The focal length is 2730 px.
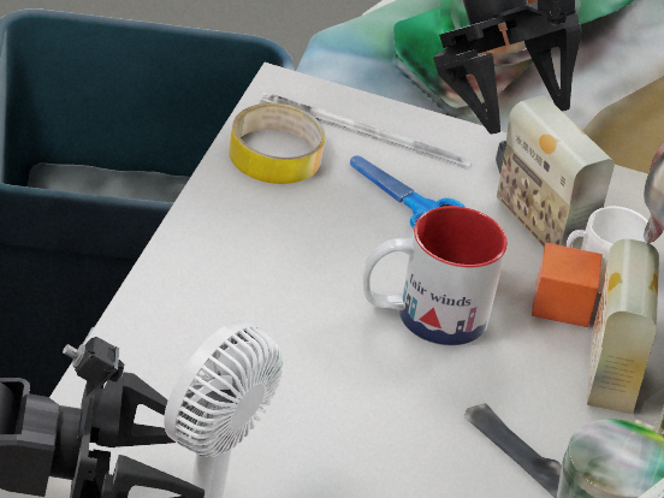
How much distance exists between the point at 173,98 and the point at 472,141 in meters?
0.587

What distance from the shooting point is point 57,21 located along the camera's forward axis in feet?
10.134

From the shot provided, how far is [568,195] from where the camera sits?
248.4 centimetres

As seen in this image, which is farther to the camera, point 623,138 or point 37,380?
point 623,138

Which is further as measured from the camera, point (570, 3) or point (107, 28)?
point (107, 28)

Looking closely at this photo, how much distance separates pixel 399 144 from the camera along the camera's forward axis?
2.637 meters

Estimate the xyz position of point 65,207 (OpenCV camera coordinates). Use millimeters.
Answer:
(-278, -43, 2849)

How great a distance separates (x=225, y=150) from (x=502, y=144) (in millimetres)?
265

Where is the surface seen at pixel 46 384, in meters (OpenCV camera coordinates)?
(-0.318, 0.151, 3.032)

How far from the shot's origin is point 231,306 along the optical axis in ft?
7.959

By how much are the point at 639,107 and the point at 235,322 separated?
4.386 feet

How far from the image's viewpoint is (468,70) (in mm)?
2489

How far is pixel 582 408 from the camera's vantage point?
238.7 centimetres

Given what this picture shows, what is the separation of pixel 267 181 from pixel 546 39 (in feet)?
0.957

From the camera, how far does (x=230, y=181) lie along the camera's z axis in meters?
2.562

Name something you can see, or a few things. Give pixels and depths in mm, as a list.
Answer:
- cream box [616,387]: 2372 mm
- white desk fan [230,379]: 2077 mm
- dark grey flat strip [508,442]: 2337 mm

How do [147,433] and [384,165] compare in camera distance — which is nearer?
[147,433]

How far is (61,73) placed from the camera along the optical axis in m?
3.131
